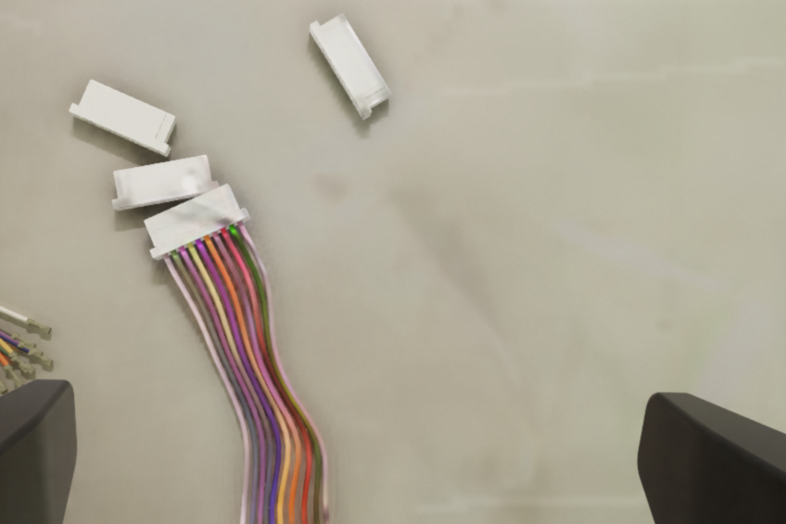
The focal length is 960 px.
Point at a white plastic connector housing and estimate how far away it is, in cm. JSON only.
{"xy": [141, 121], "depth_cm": 21.5}
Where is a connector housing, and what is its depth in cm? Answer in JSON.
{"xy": [154, 189], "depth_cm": 21.4}
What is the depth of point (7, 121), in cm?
21.9
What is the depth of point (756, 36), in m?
0.223
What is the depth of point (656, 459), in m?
0.108
